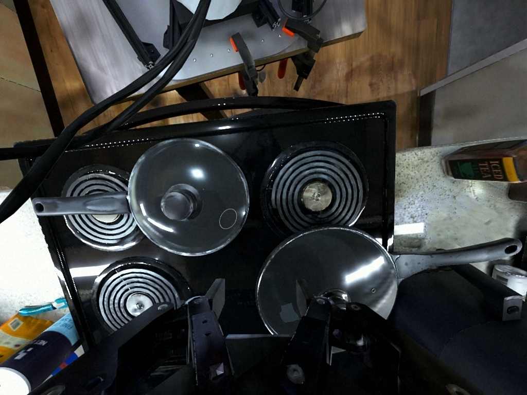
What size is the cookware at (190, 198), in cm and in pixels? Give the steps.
True span ~ 19.0 cm
Edge pixels: (144, 152), (231, 239)
Span in the image = sqrt((231 - 144)**2 + (239 - 152)**2) = 123 px
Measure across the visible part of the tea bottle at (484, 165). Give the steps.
True span ~ 8.0 cm
Edge pixels: (484, 143), (484, 181)
Span in the image = 181 - 143 = 38 px
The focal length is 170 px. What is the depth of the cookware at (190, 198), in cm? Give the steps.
Distance = focal length * true span / span in the image = 170 * 19.0 / 123 = 26.3 cm
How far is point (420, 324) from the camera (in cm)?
35.2
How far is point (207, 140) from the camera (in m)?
0.339
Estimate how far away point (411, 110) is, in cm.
120.2
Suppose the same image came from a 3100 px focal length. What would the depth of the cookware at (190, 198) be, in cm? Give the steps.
Distance = focal length * true span / span in the image = 3100 * 19.0 / 123 = 478.9 cm
